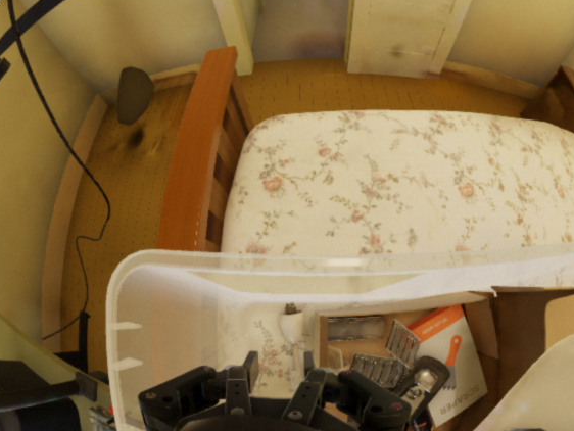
Of the pair the grey blade case at (370, 324) and point (390, 74), the one farther out is point (390, 74).
From the viewpoint of this photo, point (535, 303) is 22 centimeters away.
A straight line from point (201, 76) to the grey blade case at (370, 324) would be 52 centimeters long.
